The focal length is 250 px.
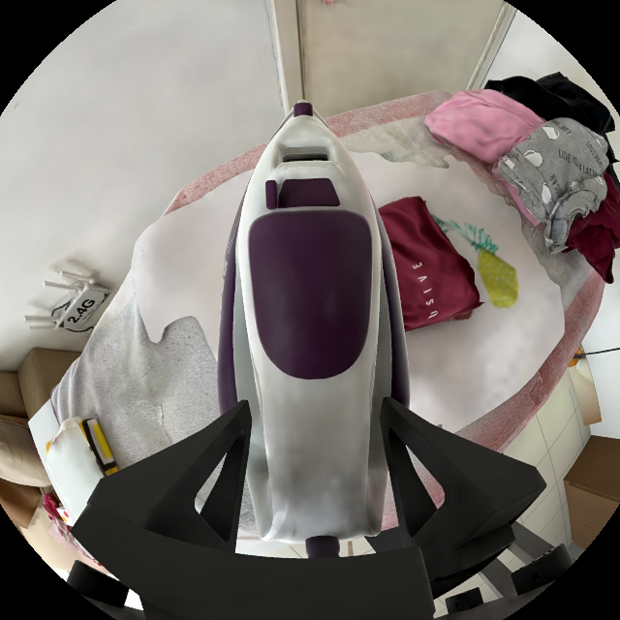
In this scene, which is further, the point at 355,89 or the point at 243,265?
the point at 355,89

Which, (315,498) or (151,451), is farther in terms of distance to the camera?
(151,451)

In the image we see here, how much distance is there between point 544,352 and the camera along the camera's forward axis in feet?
0.855

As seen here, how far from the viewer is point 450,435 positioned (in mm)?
62

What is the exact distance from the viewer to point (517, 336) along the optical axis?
0.846 feet

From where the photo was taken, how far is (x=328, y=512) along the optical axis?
0.067m

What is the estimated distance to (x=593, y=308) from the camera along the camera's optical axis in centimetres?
27.2

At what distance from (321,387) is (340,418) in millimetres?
12

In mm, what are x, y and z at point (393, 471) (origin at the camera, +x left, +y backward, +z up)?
(-34, -85, -66)

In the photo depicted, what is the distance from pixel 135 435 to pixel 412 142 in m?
0.623

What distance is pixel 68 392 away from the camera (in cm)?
25.9

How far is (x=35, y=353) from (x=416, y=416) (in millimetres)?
1085

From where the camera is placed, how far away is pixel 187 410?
0.847 ft

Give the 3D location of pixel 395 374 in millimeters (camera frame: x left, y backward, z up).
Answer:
(-47, -130, -35)

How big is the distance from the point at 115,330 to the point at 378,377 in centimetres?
35.6

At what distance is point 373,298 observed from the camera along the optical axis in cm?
6.5

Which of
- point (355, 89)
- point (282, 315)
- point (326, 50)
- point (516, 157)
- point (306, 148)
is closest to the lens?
point (282, 315)
